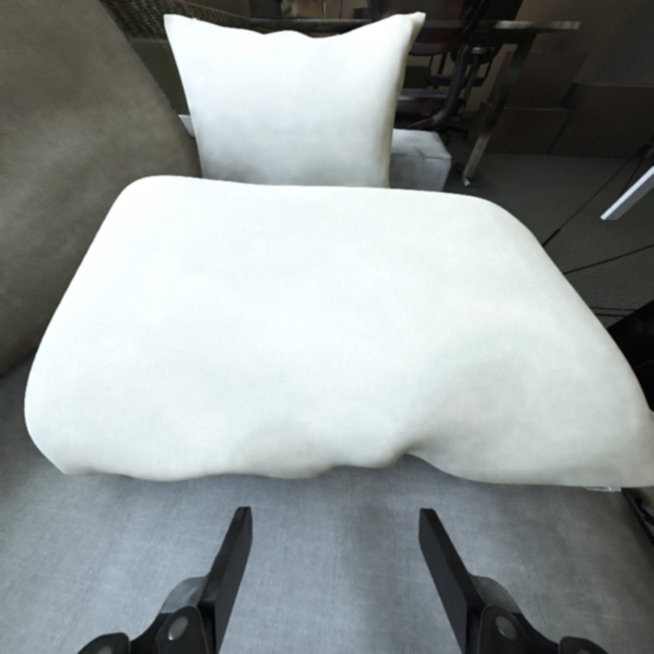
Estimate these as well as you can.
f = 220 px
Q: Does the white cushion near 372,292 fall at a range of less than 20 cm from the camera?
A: Yes
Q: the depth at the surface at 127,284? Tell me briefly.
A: Looks like 13.4 cm.
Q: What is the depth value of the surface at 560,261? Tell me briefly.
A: It's about 107.0 cm away.
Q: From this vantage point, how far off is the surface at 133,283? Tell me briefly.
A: I'd estimate 13.4 cm.
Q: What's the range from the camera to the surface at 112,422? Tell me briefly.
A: I'd estimate 11.8 cm.
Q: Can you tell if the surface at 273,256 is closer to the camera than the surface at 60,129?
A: Yes
